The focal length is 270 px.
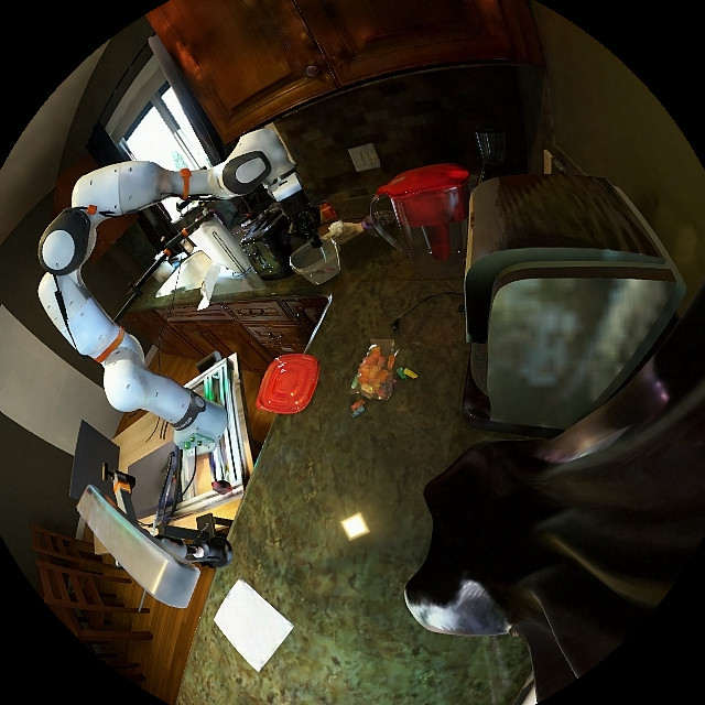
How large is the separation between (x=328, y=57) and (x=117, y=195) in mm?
565

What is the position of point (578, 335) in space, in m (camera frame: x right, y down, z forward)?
(0.199, -0.015, 0.183)

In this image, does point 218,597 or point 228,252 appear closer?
point 218,597

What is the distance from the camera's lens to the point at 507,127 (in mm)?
639

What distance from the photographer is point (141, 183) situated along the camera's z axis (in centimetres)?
32.4

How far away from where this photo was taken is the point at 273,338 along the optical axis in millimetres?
1212

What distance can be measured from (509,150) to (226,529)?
2.45m

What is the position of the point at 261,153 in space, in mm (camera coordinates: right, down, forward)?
(-193, -422, 451)

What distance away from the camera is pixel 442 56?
1.046 ft

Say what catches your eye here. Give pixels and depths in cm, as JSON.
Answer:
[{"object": "clear plastic bowl", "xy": [320, 269], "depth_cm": 76.6}, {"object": "white paper sheet", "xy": [269, 629], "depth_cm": 31.2}, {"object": "red plastic lid", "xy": [289, 378], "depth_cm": 63.9}, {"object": "water filter pitcher", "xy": [437, 240], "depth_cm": 55.4}]

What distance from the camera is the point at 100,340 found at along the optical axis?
1.321 feet

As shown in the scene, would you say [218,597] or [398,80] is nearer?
[218,597]

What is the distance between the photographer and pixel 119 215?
0.35m

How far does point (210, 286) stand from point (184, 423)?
0.71 metres

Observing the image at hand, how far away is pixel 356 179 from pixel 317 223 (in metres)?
0.59

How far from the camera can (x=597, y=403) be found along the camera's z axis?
0.25 m

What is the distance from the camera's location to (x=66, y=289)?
1.011 feet

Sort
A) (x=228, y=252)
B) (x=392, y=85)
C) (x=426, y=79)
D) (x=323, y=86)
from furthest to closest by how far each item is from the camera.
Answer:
(x=228, y=252)
(x=392, y=85)
(x=426, y=79)
(x=323, y=86)
